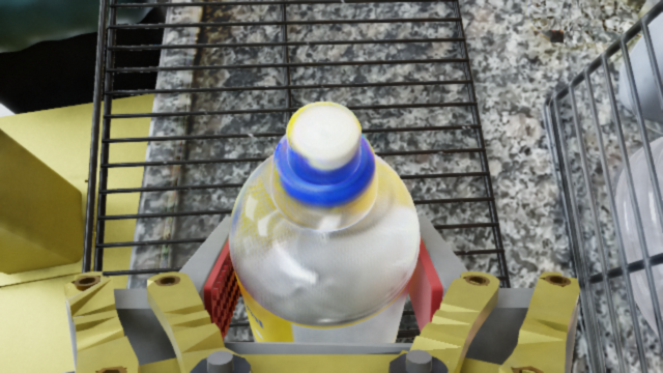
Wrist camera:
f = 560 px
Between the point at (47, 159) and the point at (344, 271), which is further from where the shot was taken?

When the point at (344, 271) and the point at (47, 159) are compared by camera distance, the farther is the point at (47, 159).

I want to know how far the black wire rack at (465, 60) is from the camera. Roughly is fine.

The camera depth at the black wire rack at (465, 60) is 0.47 m.

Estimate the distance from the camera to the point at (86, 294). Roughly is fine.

The point at (86, 294) is at a depth of 0.13 m.

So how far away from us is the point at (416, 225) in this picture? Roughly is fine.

The range from the camera to the point at (416, 225) is 0.16 m.

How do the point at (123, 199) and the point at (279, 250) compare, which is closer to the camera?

From the camera's viewpoint, the closer of the point at (123, 199) and the point at (279, 250) is the point at (279, 250).

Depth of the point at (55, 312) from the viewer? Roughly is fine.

The z-distance from the camera to the point at (55, 312) is 0.96 m.

